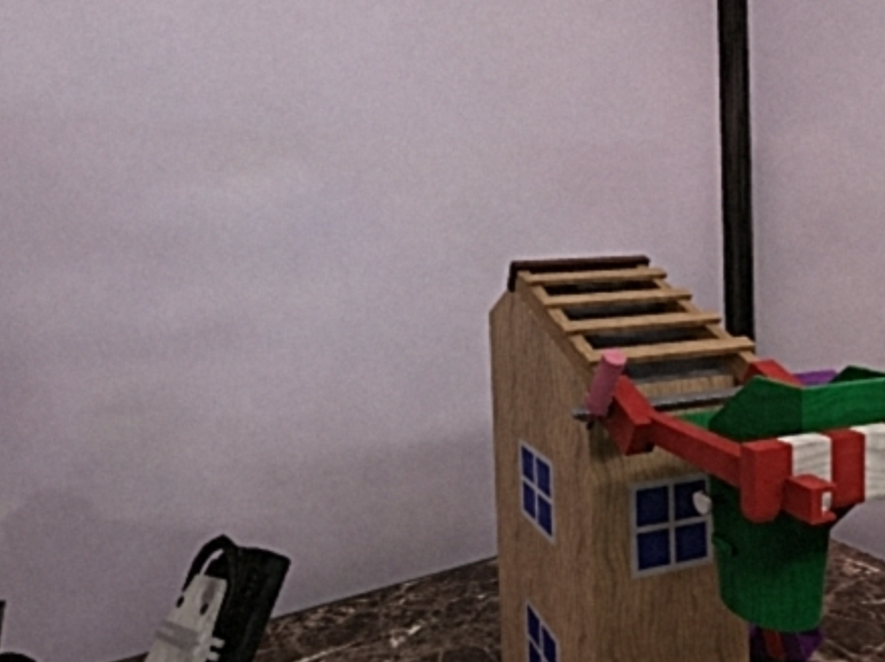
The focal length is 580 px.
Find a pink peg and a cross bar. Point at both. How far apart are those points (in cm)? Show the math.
Pink peg: pixel (597, 394), depth ≈ 31.5 cm
Cross bar: pixel (869, 473), depth ≈ 24.1 cm
Gap in the image plane ≈ 9.4 cm
Depth gap = 31.5 - 24.1 = 7.4 cm
Straight-line distance = √(gap in the image plane² + depth gap²) = √(9.4² + 7.4²) = 12.0 cm
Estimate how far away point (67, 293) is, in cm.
61.3
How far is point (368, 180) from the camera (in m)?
0.741
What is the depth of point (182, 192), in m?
0.655
